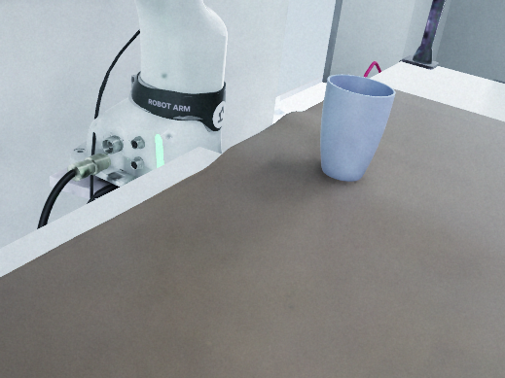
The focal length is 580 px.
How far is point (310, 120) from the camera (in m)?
0.840
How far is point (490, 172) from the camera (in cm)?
79.3
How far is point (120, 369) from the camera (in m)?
0.386
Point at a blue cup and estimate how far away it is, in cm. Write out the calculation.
Pixel: (360, 132)
Endpoints: (345, 180), (362, 76)
Apparent size = sqrt((362 - 345)^2 + (180 - 76)^2) = 105 px
Physical size: about 12.5 cm
Distance = focal length * physical size / apparent size = 580 * 12.5 / 105 = 69.0 cm
